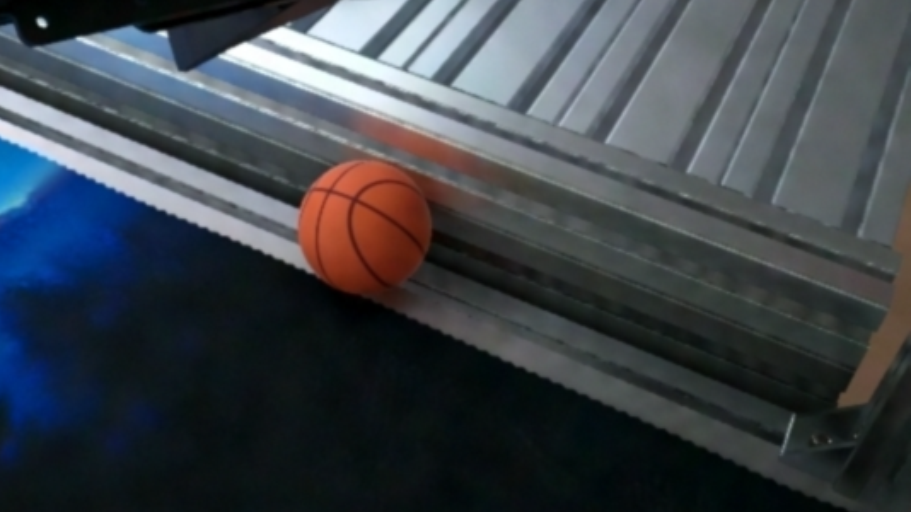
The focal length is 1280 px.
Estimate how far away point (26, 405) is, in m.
0.541
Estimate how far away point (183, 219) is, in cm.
63.9
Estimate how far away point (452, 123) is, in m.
0.599
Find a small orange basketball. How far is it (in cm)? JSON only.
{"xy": [355, 217], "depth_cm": 57.0}
